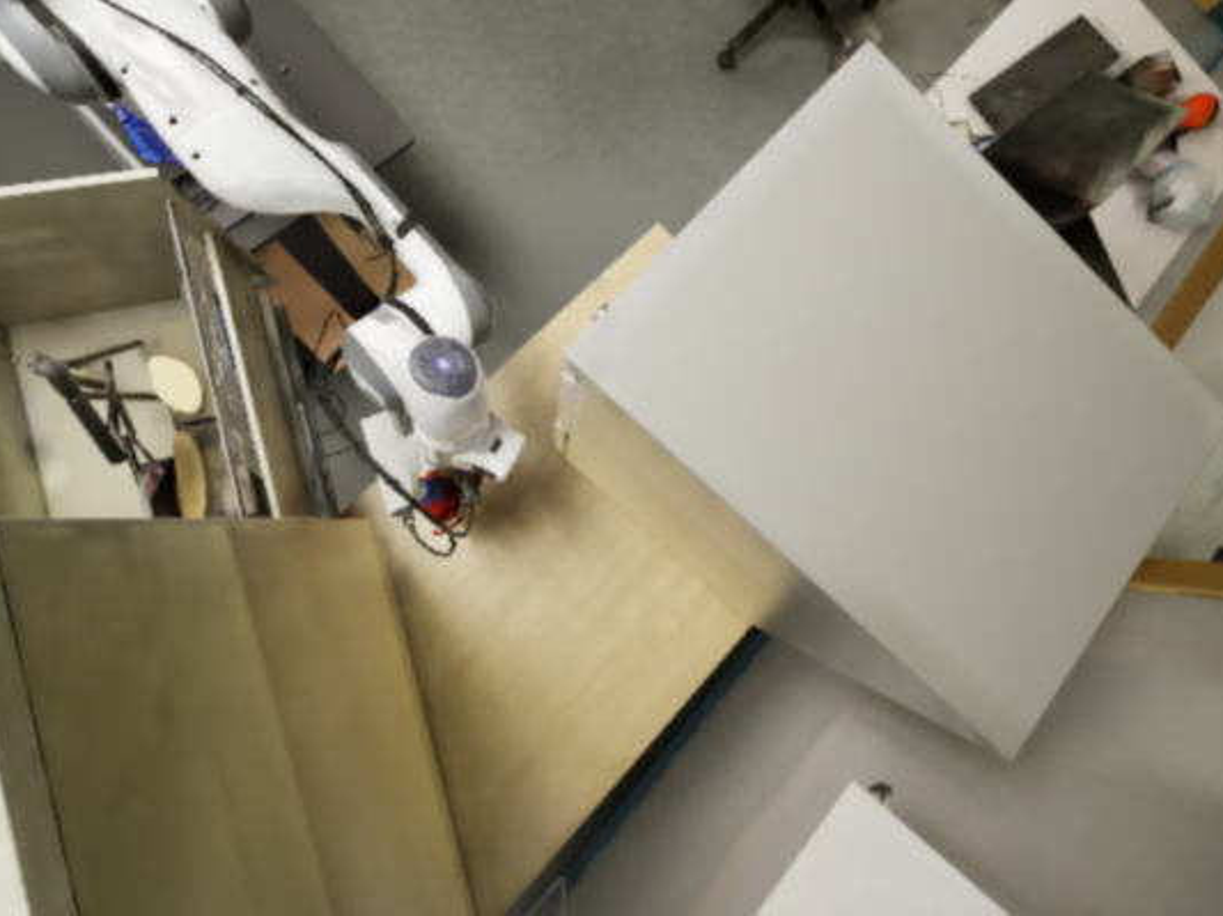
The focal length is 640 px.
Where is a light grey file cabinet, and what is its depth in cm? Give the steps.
Pixel: (985, 501)
Edge pixels: (690, 222), (1096, 628)
Size in pixels = √((1096 - 690)² + (628 - 222)²) = 574 px
Actual size ≈ 46.7 cm
Depth = focal length · actual size / size in pixels = 640 · 46.7 / 574 = 52.1 cm
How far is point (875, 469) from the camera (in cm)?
50.4
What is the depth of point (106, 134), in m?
1.093
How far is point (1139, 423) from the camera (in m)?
0.561
